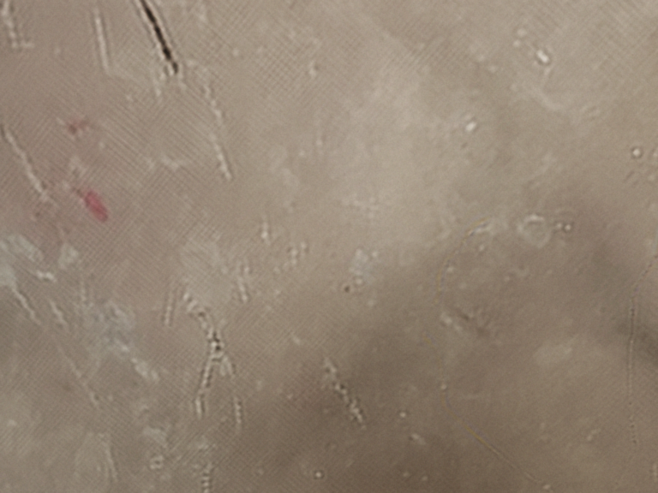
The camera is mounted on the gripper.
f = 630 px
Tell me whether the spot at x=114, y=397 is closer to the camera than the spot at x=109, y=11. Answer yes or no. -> no
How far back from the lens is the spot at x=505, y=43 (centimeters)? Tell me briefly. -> Roughly 10.1 cm from the viewpoint.
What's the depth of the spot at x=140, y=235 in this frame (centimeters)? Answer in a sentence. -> The spot at x=140, y=235 sits about 11.0 cm away.
